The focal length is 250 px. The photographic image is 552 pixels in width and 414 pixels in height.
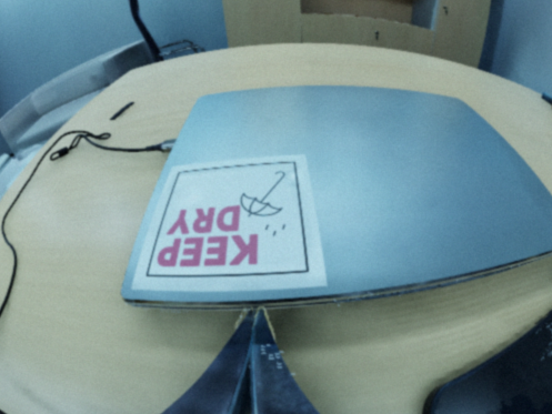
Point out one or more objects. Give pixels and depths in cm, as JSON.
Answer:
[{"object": "laptop", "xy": [374, 159], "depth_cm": 15.6}, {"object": "black cable", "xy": [60, 151], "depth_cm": 24.4}]

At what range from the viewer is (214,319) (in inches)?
4.41

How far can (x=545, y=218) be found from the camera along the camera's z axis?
0.370 ft

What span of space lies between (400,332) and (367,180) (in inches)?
3.38

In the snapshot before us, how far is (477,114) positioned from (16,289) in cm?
48.5

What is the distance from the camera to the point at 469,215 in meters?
0.119

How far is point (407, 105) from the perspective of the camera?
21.6 centimetres

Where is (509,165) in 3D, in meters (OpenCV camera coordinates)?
(0.202, -0.040, 0.153)

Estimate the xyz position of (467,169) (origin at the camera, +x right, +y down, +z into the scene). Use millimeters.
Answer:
(140, -30, 148)

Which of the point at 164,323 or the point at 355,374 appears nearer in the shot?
the point at 355,374

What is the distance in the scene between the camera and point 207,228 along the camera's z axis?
124 millimetres

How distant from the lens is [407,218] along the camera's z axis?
12.1 centimetres

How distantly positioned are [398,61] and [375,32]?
1.318m

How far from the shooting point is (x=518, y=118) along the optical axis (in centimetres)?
28.9

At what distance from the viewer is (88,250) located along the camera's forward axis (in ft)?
0.472

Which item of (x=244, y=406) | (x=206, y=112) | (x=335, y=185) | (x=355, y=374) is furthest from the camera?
(x=206, y=112)

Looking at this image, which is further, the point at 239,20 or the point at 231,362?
the point at 239,20

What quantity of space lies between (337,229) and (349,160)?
0.057m
